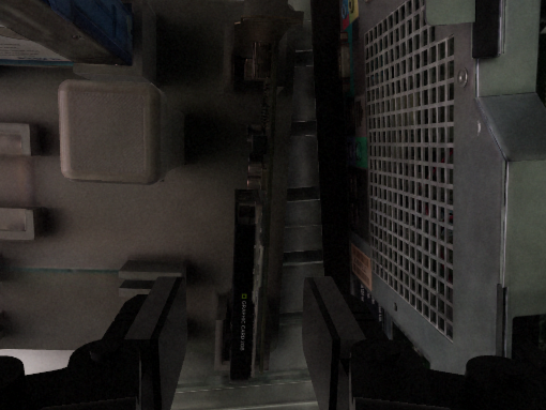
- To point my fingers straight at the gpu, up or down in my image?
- up
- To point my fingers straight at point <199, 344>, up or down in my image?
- down
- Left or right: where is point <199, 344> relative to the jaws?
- left
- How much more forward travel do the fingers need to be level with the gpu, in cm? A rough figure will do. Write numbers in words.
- five centimetres
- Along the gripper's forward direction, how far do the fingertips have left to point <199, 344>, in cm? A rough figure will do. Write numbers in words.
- fifteen centimetres
